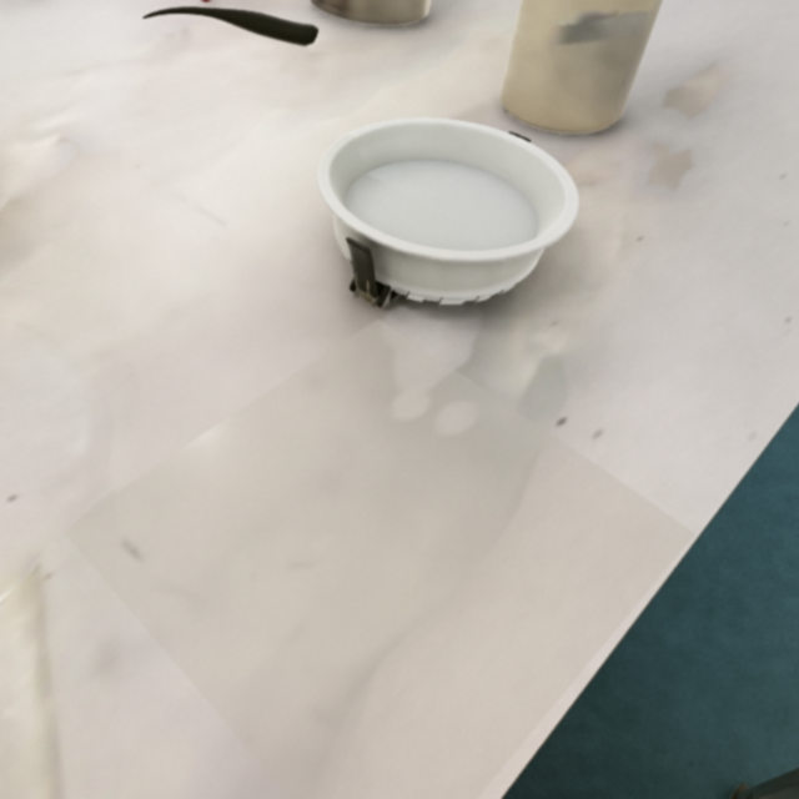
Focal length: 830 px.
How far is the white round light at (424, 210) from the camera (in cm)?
51.3
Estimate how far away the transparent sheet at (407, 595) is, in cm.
38.4
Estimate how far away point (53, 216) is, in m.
0.581
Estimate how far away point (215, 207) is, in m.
0.593
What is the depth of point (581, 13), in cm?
60.8
